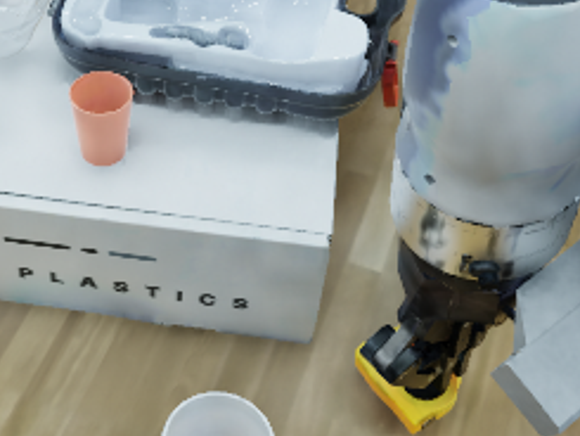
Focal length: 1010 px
What's the camera's distance to the orange cup at (102,138)? Answer in inches. Roughly is fine. approx. 25 inches
Is point (420,242) in excess of 8 inches from the lens? Reply YES or NO. YES
Need depth of point (79,361) from the camera. Answer in inches. Roughly is fine. approx. 27 inches
Estimate the distance from the camera to point (365,389). Answer in inches. Roughly is fine. approx. 28 inches
